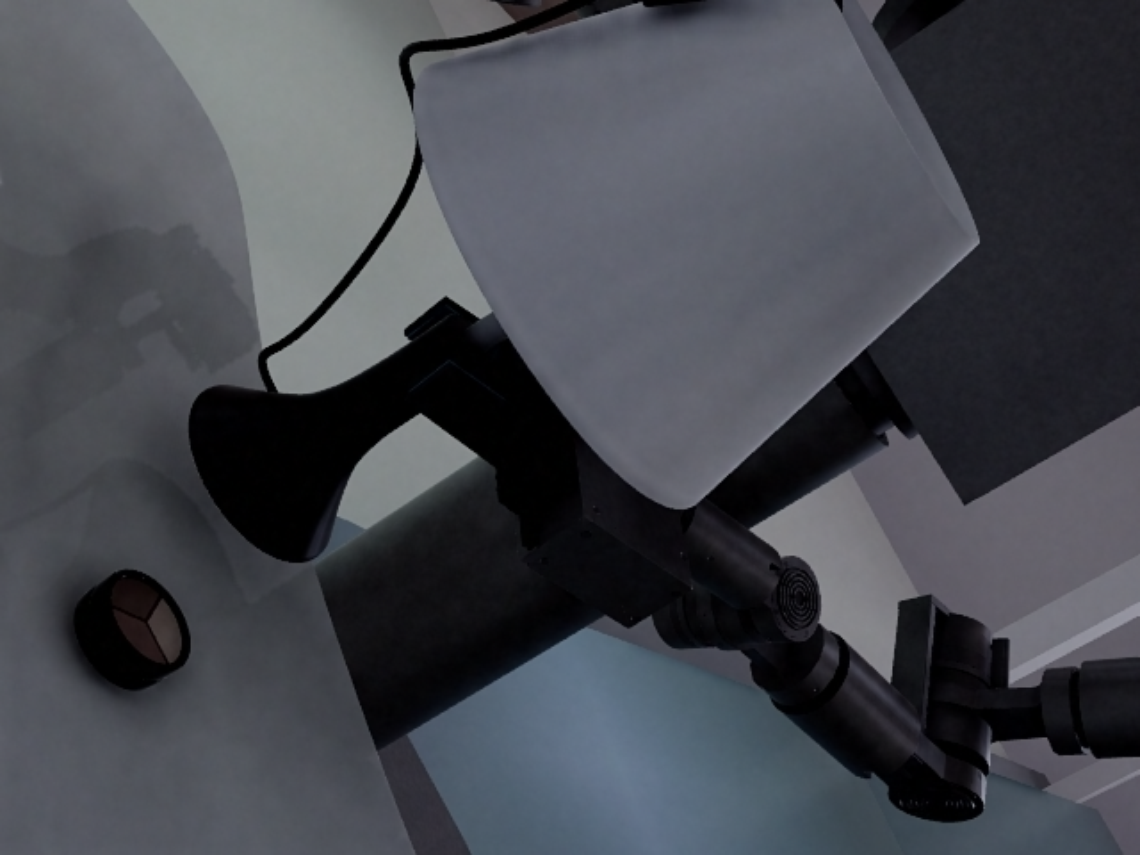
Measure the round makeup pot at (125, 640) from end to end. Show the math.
Actual size ≈ 4.8 cm
Edges: (99, 582), (163, 678)
Size in the image = √((163 - 99)² + (678 - 582)²) = 115 px
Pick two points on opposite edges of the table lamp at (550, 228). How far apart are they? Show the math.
Actual size ≈ 19.1 cm
Edges: (495, 44), (625, 480)
Size in the image = √((625 - 495)² + (480 - 44)²) = 455 px
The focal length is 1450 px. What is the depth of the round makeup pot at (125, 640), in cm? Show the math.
Depth = focal length · actual size / size in the image = 1450 · 4.8 / 115 = 60.5 cm
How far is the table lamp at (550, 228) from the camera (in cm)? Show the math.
Depth = focal length · actual size / size in the image = 1450 · 19.1 / 455 = 60.9 cm
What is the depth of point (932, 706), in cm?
101.8
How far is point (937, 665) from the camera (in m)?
1.038
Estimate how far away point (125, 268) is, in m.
0.813
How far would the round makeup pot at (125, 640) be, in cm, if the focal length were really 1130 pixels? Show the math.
Depth = focal length · actual size / size in the image = 1130 · 4.8 / 115 = 47.2 cm
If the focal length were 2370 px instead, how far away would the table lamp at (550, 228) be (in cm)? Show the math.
Depth = focal length · actual size / size in the image = 2370 · 19.1 / 455 = 99.5 cm
